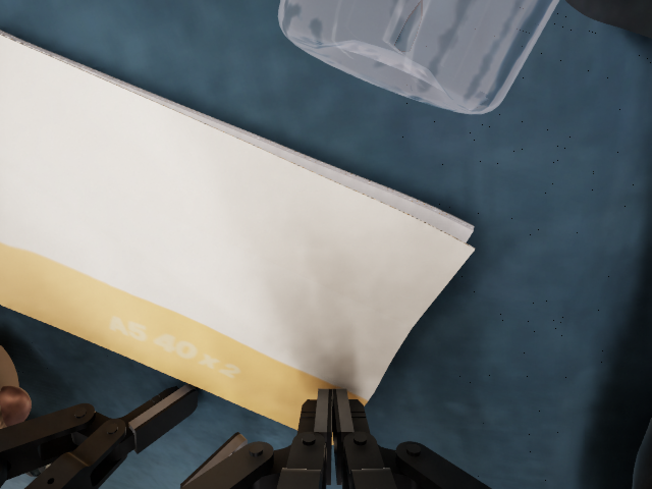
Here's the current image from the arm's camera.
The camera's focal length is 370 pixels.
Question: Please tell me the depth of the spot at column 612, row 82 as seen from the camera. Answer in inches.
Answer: Roughly 4.1 in

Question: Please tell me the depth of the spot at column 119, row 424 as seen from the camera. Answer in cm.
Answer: Roughly 19.0 cm

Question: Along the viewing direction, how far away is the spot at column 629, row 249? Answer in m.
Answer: Roughly 0.124 m

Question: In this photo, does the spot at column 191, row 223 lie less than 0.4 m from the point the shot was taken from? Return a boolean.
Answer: True

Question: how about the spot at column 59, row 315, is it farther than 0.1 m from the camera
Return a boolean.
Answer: True

